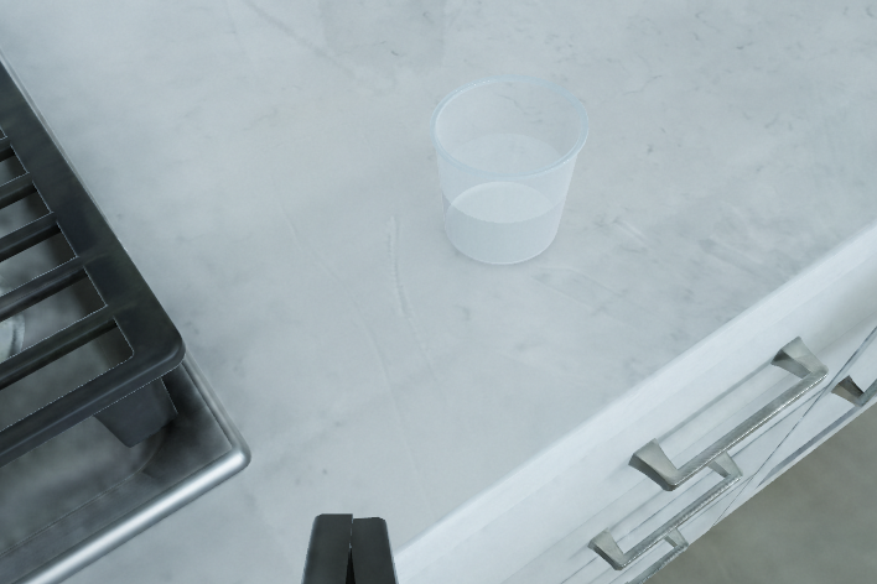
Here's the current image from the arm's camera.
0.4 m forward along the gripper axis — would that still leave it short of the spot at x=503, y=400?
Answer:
no
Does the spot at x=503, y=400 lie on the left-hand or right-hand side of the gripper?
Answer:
right
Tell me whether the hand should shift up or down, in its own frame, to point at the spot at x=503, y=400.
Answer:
down
